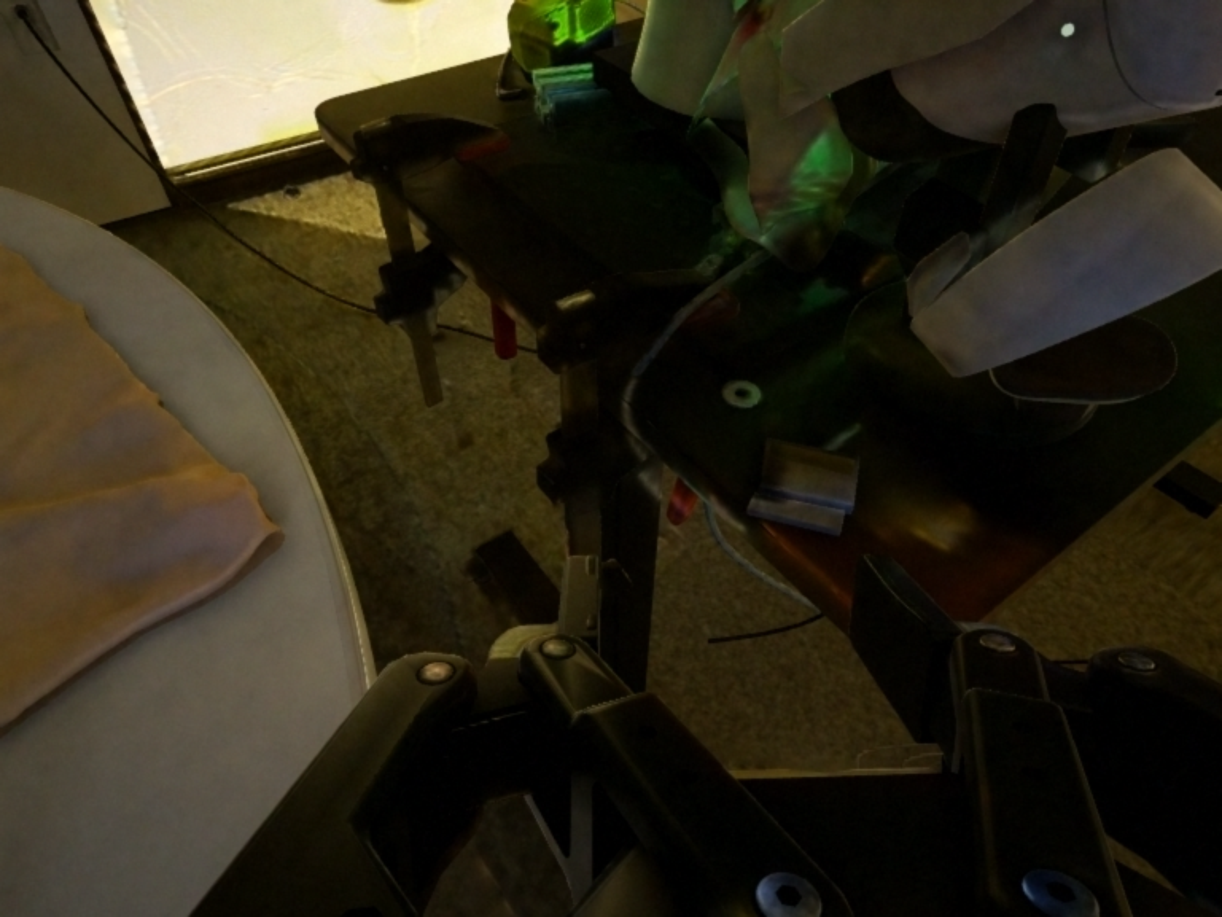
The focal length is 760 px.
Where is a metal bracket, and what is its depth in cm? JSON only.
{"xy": [786, 478], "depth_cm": 32.7}
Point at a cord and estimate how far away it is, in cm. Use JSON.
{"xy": [659, 344], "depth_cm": 37.6}
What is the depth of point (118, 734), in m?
0.280
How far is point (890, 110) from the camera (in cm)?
27.4
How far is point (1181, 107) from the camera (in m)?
0.219
